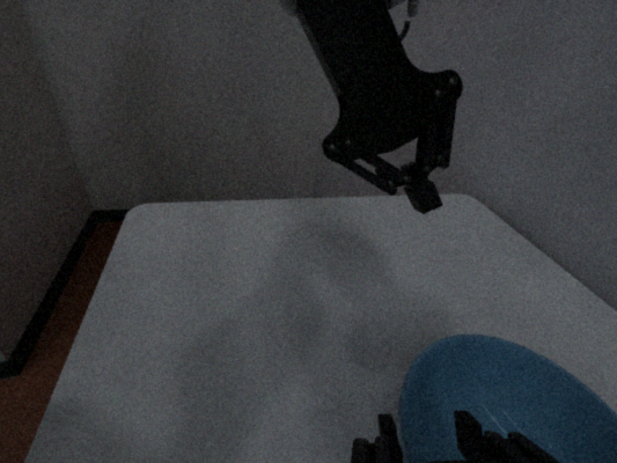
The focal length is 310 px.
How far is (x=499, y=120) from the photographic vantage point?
1.746 feet

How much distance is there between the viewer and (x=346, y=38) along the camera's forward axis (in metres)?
0.173

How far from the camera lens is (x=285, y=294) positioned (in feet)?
1.161

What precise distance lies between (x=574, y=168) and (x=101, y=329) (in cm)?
60.1

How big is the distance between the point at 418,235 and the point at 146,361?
380 millimetres

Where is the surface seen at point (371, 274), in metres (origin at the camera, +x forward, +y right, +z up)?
(0.392, 0.080, -0.055)

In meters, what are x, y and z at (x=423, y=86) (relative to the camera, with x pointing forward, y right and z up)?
(0.179, 0.067, 0.085)

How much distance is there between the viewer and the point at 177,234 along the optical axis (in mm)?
426

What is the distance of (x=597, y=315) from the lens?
36.4 centimetres

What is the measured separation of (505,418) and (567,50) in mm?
485

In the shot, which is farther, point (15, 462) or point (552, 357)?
point (15, 462)

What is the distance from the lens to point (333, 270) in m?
0.393

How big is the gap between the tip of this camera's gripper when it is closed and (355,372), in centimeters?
12.2

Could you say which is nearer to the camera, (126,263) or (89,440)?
(89,440)

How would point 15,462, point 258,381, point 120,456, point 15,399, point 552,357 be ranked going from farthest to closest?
1. point 15,399
2. point 15,462
3. point 552,357
4. point 258,381
5. point 120,456

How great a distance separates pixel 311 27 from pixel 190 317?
274mm

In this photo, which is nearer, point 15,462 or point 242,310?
point 242,310

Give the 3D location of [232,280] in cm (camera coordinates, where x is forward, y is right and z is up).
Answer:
(36.5, -8.6, -5.6)

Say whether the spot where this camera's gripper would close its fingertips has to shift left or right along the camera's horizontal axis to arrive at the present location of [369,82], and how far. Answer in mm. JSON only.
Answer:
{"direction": "left", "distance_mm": 28}

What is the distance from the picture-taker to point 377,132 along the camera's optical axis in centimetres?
18.6

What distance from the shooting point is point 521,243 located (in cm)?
48.0

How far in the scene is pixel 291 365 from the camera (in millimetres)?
285

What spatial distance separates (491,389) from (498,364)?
0.024 m

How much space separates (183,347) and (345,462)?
16.7 cm

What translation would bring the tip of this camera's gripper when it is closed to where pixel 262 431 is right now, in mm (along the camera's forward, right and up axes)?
(75, -98, -42)

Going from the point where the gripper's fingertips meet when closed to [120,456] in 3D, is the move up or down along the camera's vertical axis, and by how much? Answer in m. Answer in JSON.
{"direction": "down", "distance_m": 0.045}

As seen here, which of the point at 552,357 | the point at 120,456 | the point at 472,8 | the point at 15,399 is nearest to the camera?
the point at 120,456
